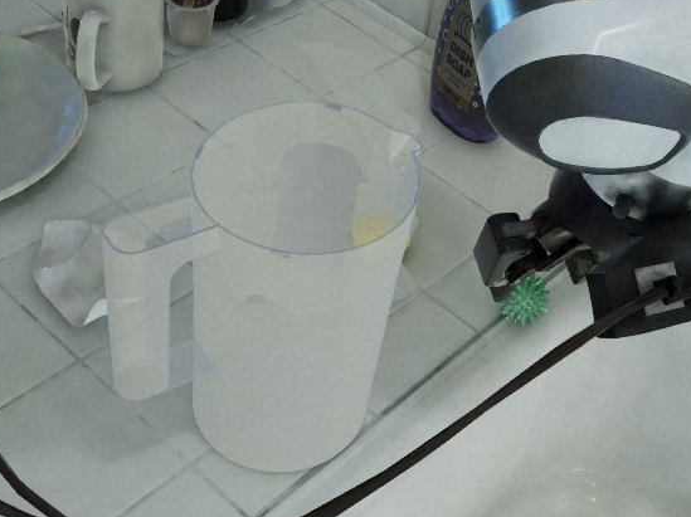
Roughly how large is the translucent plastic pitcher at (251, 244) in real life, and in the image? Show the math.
Actual size ≈ 21.8 cm
Opposite edges: (205, 436), (287, 100)
Size in pixels = sqrt((287 - 205)^2 + (436 - 100)^2) = 346 px
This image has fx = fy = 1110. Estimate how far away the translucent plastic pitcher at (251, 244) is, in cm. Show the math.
Distance from the camera = focal length * actual size / size in pixels = 1110 * 21.8 / 346 = 69.9 cm
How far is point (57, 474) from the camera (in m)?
0.675
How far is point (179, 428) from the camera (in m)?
0.716
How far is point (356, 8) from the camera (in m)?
1.143
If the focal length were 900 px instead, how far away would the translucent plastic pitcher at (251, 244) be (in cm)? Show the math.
Distance from the camera = focal length * actual size / size in pixels = 900 * 21.8 / 346 = 56.7 cm
